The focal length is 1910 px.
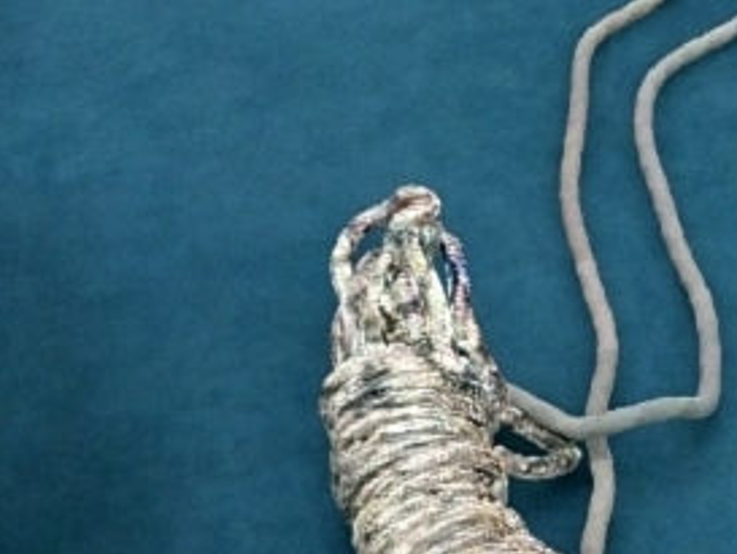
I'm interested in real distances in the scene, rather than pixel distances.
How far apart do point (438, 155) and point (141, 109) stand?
0.104 m

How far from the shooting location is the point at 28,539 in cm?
49.7

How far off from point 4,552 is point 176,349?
0.085m

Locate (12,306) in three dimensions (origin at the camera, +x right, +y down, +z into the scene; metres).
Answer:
(-0.106, 0.009, 0.568)

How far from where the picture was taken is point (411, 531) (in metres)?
0.444

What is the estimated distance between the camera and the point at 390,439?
46.9cm

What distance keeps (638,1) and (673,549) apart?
0.241m

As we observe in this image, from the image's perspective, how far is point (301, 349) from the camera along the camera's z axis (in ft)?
1.789

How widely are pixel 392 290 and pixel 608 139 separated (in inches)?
5.20

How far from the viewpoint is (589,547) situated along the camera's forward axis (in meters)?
0.471

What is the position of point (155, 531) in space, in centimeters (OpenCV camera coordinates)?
(-5.6, 6.6, 49.7)

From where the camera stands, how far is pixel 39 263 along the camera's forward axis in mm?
582

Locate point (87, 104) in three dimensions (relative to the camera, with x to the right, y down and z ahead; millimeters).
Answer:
(-94, -58, 643)

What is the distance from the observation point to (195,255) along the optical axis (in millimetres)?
580

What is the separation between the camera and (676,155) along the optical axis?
601 millimetres

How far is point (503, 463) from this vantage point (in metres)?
0.483
